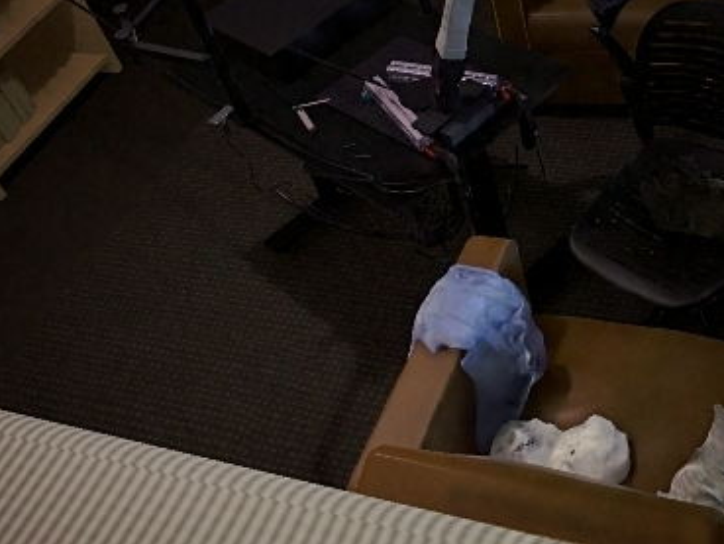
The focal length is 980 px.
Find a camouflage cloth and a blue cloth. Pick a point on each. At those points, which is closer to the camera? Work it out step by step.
Camouflage cloth: pixel (681, 201), depth: about 231.5 cm
Blue cloth: pixel (493, 354), depth: about 194.2 cm
Compare the depths: 194.2 < 231.5
Closer to the camera: blue cloth
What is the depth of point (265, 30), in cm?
261.6
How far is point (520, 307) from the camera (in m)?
2.00
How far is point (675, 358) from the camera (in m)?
2.06
